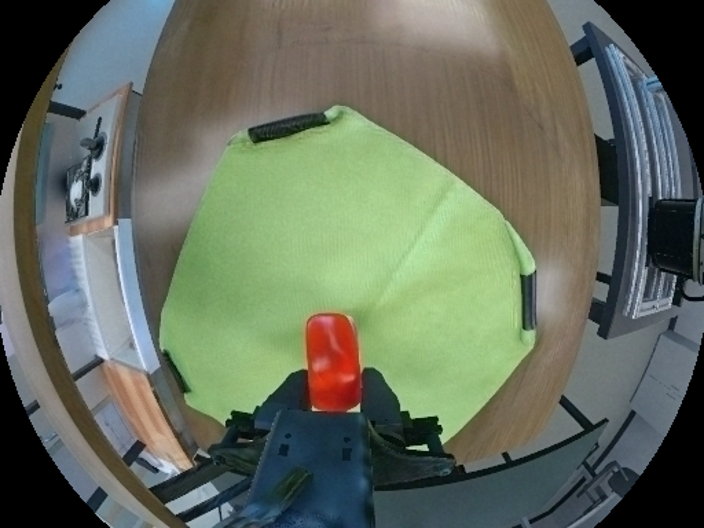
Tell me whether the spot at pixel (x=358, y=161) is closer to the camera than the spot at pixel (x=171, y=344). (yes/no)
Answer:
Yes
Identify the one closer to the camera: the spot at pixel (x=359, y=516) or the spot at pixel (x=382, y=228).
Answer:
The spot at pixel (x=359, y=516)
Using depth, how far is the spot at pixel (x=358, y=161) from the spot at pixel (x=171, y=344) (cm)?
Answer:
21.2 centimeters
Estimate how far from the lens the spot at pixel (x=314, y=80) is. (in cm)
Answer:
13.5 centimeters
does the spot at pixel (x=377, y=29) exceed 30 centimeters in distance from the camera
(yes/no)
Answer:
No
